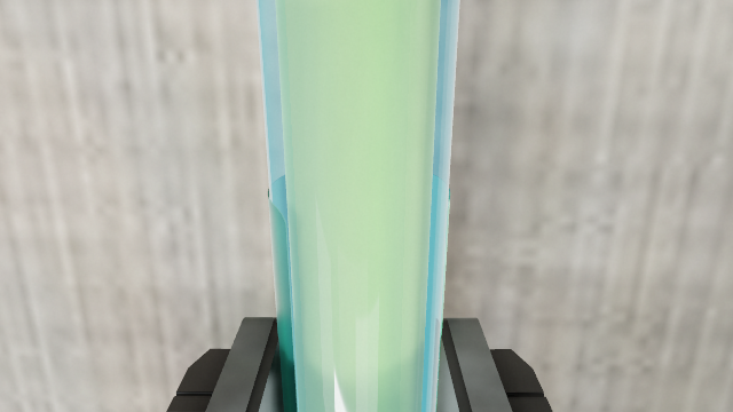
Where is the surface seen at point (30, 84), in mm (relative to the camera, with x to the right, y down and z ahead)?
(-71, -26, 118)

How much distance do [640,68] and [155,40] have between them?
0.10 m

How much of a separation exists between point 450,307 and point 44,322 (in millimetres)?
99

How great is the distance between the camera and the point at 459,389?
73 mm

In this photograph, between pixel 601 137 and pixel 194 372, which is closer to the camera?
pixel 194 372

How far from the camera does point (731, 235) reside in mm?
123

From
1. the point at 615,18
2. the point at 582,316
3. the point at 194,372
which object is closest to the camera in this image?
the point at 194,372

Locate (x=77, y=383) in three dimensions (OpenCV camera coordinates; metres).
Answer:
(-0.074, 0.045, 0.143)

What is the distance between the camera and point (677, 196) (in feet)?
0.39

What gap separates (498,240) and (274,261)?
0.06m

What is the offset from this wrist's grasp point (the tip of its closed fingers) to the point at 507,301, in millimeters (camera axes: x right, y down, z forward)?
(34, -7, 40)

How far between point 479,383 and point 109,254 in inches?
3.71

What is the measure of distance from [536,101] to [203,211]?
0.08 m

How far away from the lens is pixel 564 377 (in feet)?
0.45

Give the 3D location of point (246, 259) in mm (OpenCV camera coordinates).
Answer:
(-28, 12, 129)

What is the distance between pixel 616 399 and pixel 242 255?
9.8cm

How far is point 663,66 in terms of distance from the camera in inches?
4.40

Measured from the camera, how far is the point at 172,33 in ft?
0.37

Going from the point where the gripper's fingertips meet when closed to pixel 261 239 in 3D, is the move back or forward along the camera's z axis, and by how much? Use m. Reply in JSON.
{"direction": "forward", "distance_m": 0.037}

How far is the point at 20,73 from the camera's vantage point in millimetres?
117

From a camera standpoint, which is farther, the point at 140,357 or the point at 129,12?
the point at 140,357

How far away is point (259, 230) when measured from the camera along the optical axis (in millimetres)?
127

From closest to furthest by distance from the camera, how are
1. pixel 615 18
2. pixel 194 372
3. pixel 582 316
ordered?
pixel 194 372
pixel 615 18
pixel 582 316

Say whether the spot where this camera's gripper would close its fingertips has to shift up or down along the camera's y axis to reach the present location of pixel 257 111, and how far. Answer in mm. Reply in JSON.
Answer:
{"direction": "up", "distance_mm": 50}

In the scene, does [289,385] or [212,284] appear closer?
[289,385]

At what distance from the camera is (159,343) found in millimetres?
138

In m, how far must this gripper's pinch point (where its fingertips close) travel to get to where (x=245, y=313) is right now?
0.05
